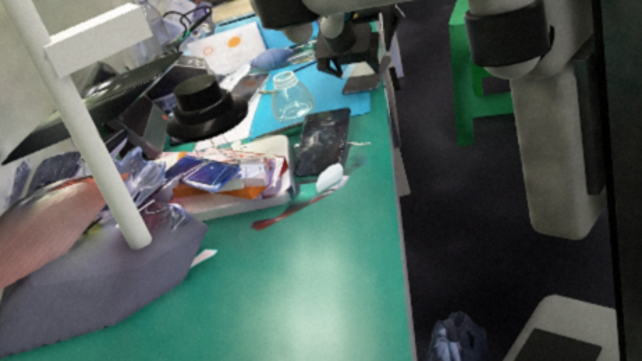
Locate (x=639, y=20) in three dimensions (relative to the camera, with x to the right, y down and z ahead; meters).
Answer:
(0.388, -0.195, 0.842)

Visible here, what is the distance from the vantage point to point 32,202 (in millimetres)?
1043

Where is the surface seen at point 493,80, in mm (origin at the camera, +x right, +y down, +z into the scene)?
(749, -435, 3038)

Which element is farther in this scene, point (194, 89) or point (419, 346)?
point (419, 346)

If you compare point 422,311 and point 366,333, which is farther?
point 422,311

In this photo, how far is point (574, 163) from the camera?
0.98 m

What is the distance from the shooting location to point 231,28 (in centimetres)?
163.8

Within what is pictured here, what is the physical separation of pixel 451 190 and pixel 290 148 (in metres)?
1.29

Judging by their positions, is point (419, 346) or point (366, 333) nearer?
point (366, 333)

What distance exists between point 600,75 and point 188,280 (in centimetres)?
62.6

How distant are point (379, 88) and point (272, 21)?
529mm

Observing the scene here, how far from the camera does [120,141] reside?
1.31m

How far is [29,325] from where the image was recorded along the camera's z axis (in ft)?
3.18

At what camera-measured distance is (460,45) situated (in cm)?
246.7

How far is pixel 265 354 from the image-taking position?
2.703ft

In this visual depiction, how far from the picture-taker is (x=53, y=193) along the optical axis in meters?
1.04

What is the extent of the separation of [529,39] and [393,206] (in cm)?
31.2
